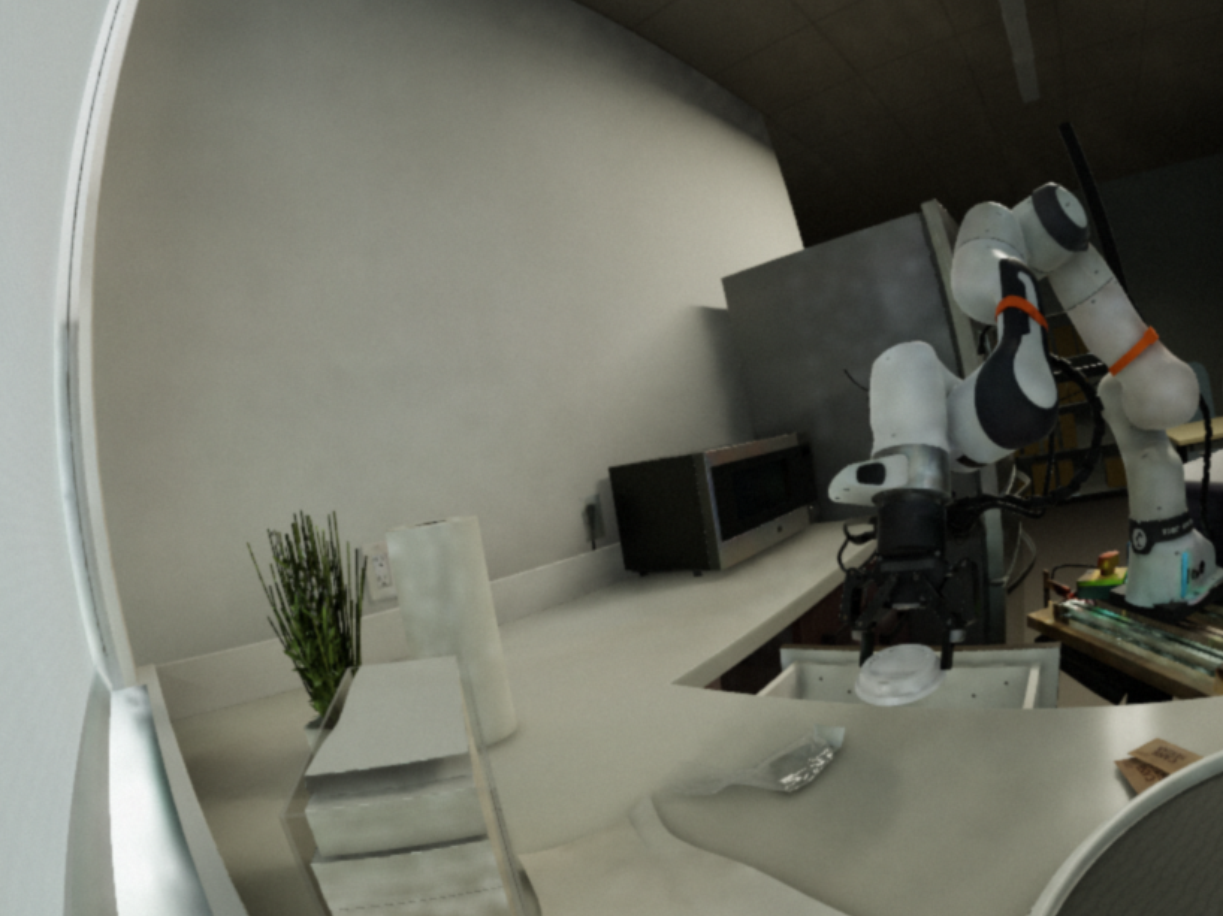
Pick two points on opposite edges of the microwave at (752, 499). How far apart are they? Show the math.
Physical size ≈ 27.6 cm
Edges: (744, 444), (760, 551)
Size in pixels = √((760 − 744)² + (551 − 444)²) = 108 px
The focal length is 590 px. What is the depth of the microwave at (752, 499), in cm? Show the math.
Distance = focal length × physical size / size in pixels = 590 × 27.6 / 108 = 150.8 cm
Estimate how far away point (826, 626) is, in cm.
112.6
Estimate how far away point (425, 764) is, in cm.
27.7
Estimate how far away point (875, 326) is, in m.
1.58
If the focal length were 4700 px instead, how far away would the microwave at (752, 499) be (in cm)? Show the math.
Distance = focal length × physical size / size in pixels = 4700 × 27.6 / 108 = 1201.1 cm
